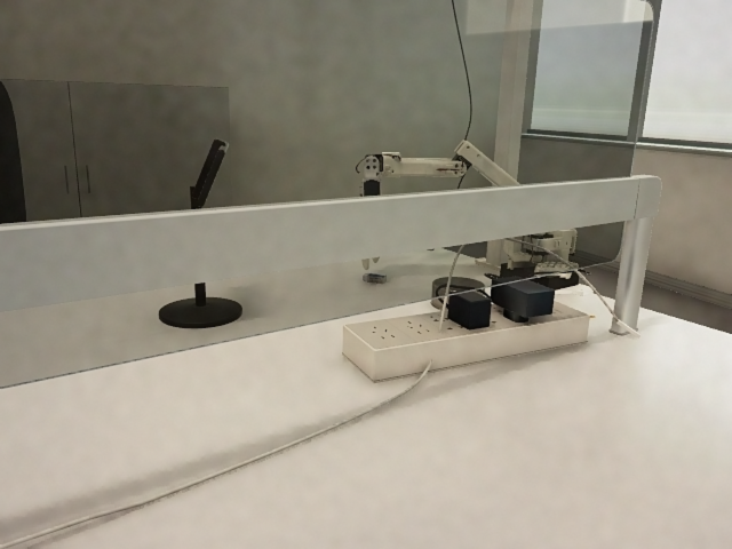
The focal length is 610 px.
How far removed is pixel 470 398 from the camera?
2.015 feet

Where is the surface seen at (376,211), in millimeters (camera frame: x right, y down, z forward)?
(9, -53, 515)

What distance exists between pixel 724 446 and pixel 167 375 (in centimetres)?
53.8

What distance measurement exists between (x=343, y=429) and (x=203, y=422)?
0.419ft

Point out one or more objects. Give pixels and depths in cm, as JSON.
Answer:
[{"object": "black plug", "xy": [471, 313], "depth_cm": 68.6}, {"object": "white power strip", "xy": [420, 335], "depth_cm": 67.2}]

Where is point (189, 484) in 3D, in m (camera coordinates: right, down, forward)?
(-0.133, 0.157, 0.459)

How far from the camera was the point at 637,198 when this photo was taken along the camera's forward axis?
741 millimetres

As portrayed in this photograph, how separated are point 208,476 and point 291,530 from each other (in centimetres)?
8.8

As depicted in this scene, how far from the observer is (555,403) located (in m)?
0.610

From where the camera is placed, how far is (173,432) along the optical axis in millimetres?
535

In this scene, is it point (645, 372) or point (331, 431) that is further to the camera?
point (645, 372)

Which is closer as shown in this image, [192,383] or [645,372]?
[192,383]

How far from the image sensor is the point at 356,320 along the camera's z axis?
32.48 inches

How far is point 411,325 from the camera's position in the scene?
27.67 inches

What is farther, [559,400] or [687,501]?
[559,400]

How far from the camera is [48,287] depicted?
38.0 centimetres

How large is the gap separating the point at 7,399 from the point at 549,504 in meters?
0.499

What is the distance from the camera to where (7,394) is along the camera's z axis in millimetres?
596
